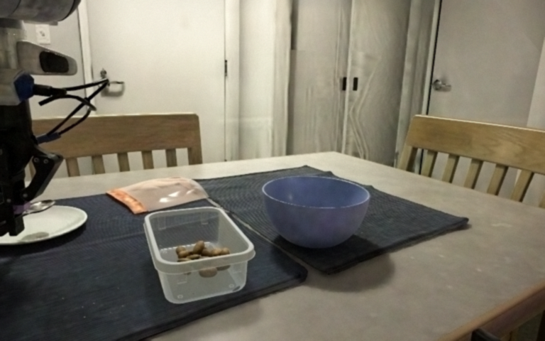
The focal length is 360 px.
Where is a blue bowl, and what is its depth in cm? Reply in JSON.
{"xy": [323, 213], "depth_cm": 44.4}
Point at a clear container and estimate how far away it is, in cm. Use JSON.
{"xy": [194, 276], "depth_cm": 36.1}
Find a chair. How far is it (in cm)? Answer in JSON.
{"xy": [504, 150], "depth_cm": 88.3}
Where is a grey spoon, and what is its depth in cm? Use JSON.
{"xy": [38, 208], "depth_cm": 50.5}
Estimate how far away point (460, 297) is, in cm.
40.1
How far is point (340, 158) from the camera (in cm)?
109.4
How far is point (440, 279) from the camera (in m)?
0.436
